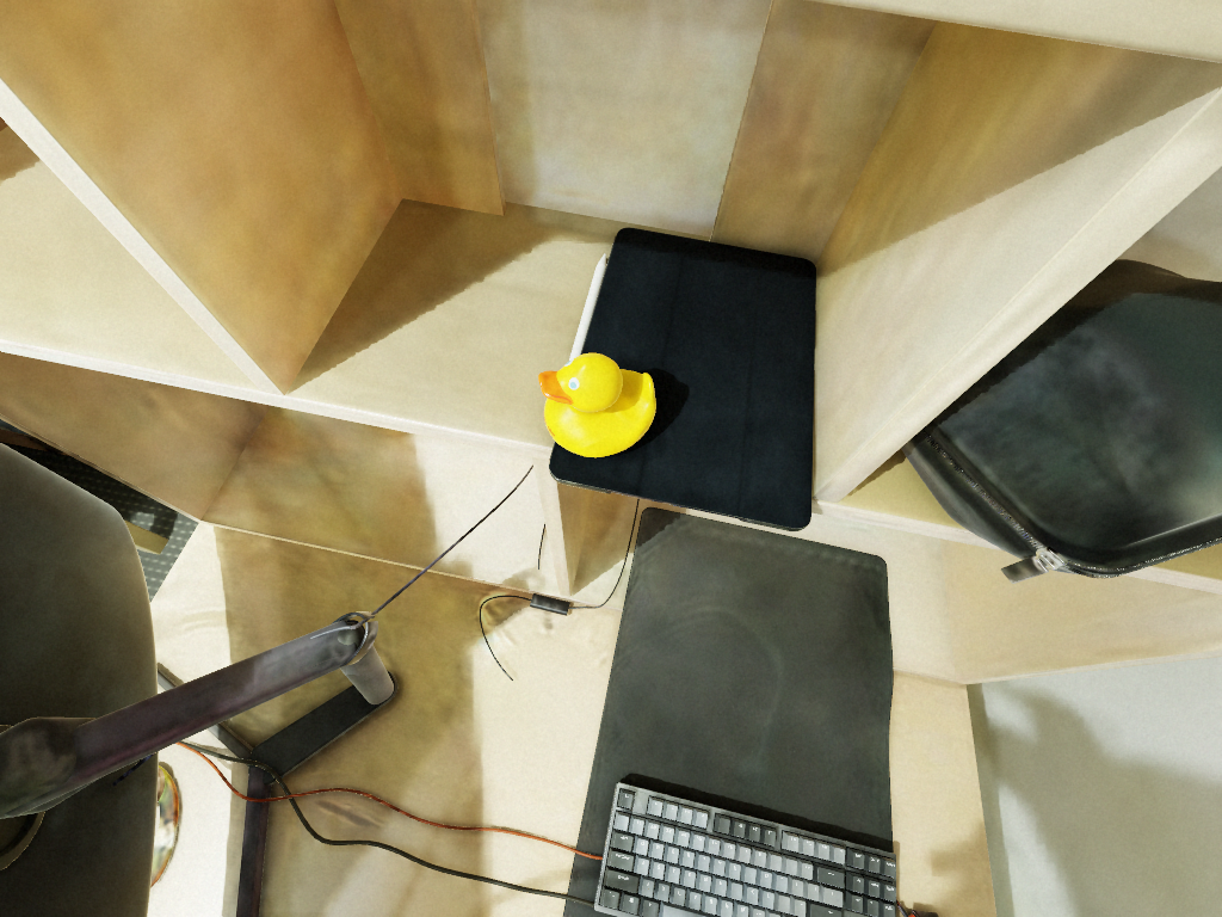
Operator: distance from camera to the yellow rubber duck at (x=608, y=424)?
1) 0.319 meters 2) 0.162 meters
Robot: 1
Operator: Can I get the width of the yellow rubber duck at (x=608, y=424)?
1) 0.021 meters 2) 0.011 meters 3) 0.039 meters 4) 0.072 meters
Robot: 4
